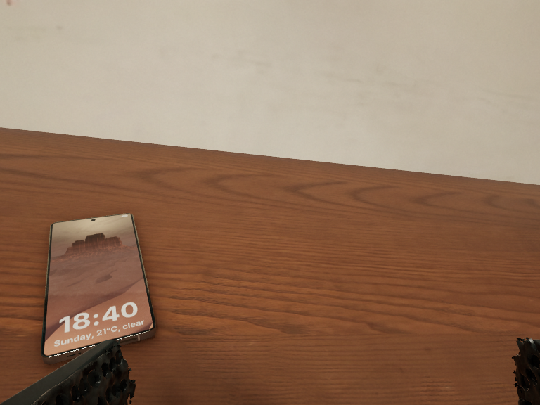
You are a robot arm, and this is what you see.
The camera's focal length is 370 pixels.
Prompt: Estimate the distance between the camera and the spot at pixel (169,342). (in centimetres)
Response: 29.5

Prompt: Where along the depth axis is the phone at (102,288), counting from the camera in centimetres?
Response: 31.9

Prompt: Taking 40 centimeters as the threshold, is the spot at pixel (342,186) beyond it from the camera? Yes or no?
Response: yes

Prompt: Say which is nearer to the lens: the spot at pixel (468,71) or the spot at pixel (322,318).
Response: spot at pixel (322,318)

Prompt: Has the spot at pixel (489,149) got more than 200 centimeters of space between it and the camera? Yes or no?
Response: no

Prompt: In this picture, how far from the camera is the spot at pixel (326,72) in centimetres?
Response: 55.2

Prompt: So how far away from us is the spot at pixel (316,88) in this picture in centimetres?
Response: 56.3

